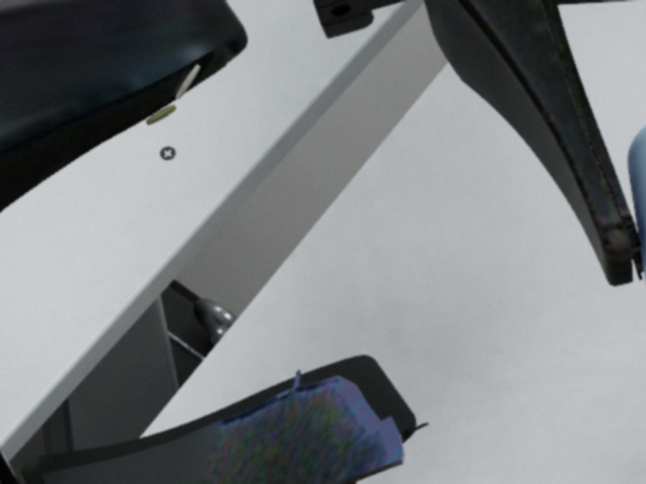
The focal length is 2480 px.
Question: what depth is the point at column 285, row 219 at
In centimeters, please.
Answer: The point at column 285, row 219 has a depth from the camera of 162.0 centimetres.

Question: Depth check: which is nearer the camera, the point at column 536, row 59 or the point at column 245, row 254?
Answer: In the depth comparison of the point at column 536, row 59 and the point at column 245, row 254, the closer one is the point at column 536, row 59.

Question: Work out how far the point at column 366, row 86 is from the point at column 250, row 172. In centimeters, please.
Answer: A string stretched from the point at column 366, row 86 to the point at column 250, row 172 would measure 87.4 centimetres.

